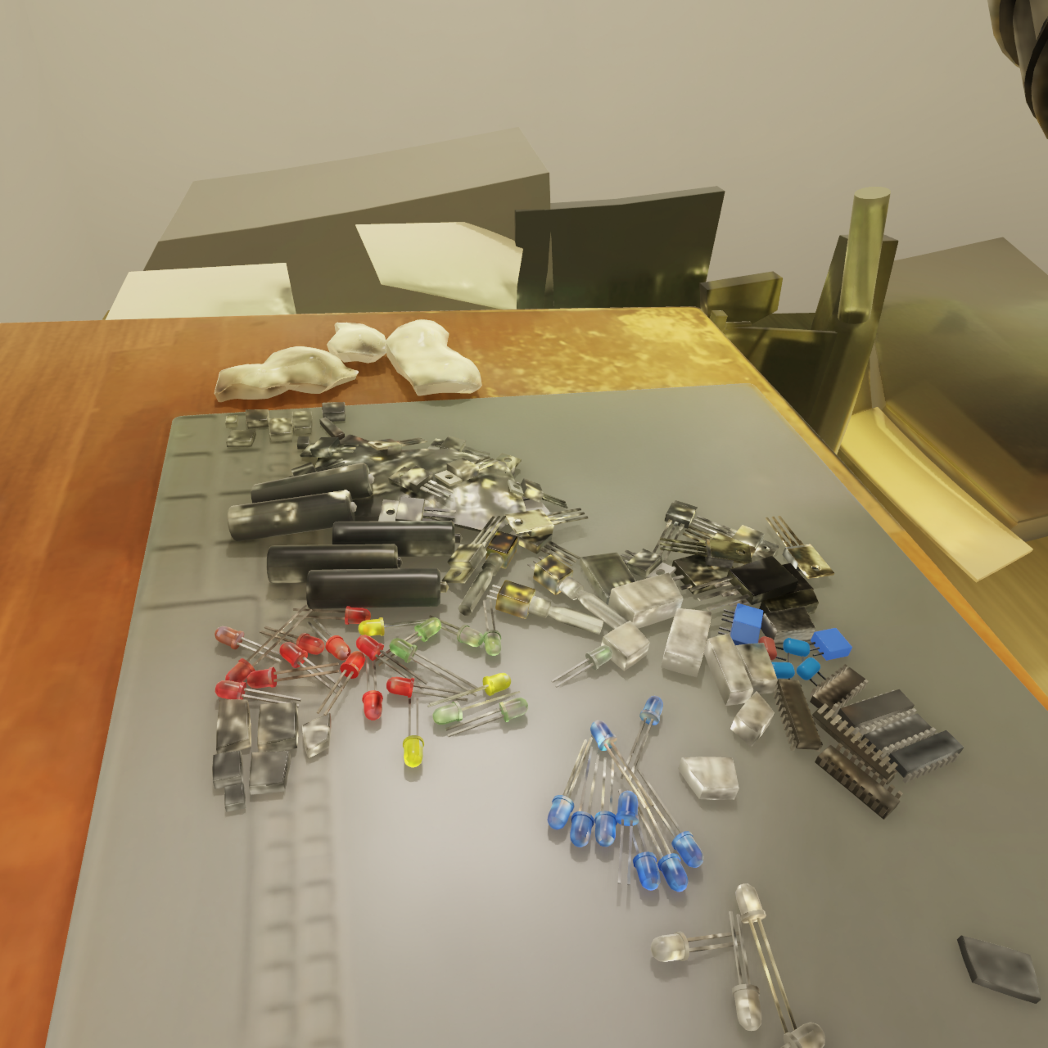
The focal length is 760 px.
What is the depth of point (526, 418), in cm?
38.7
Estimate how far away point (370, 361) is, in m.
0.428
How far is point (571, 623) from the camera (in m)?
0.272
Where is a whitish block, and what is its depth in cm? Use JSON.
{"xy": [753, 724], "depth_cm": 23.8}
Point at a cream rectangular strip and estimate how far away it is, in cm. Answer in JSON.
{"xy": [907, 490], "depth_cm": 124.5}
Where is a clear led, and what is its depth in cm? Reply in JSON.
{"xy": [743, 895], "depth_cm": 19.7}
